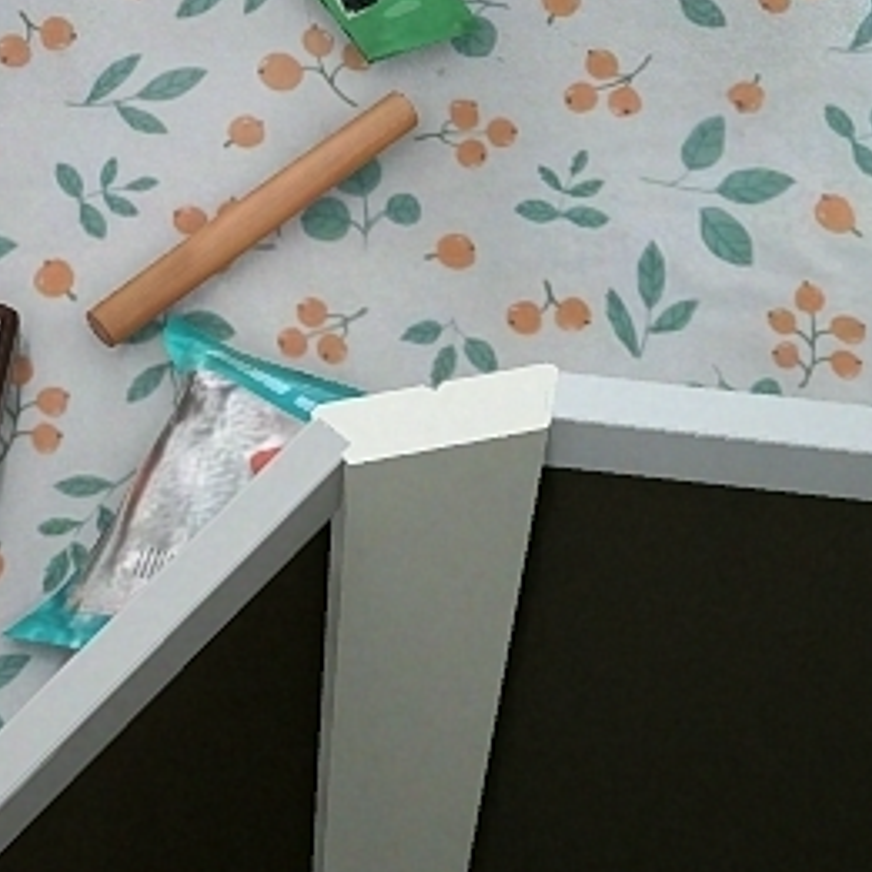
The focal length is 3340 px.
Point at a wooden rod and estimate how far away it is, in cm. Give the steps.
Position in the image: (205, 255)
Endpoints: (94, 333), (410, 103)
Size in the image = √((410 − 94)² + (333 − 103)²) = 391 px
True size ≈ 24.5 cm
Distance = focal length × true size / size in the image = 3340 × 24.5 / 391 = 209.3 cm
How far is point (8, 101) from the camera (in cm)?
205.3
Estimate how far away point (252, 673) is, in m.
0.918
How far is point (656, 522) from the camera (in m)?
0.914
